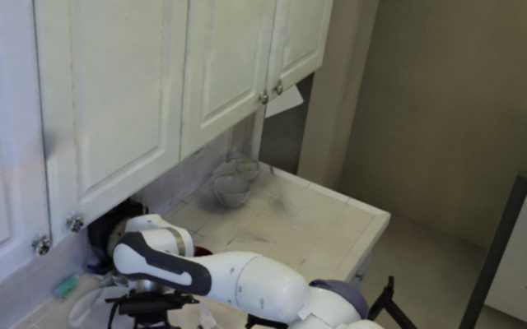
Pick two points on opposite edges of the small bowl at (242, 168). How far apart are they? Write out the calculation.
Actual size: about 9.4 cm
Opposite edges: (234, 162), (256, 173)
Size in the image = sqrt((256 - 234)^2 + (173 - 162)^2) = 25 px
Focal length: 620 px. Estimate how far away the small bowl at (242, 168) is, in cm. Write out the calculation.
Depth = focal length * actual size / size in the image = 620 * 9.4 / 25 = 233.1 cm
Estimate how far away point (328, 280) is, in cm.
115.4
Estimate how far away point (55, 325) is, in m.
1.577
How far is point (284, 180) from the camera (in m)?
2.278
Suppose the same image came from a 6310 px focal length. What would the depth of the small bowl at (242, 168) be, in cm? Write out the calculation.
Depth = focal length * actual size / size in the image = 6310 * 9.4 / 25 = 2372.6 cm
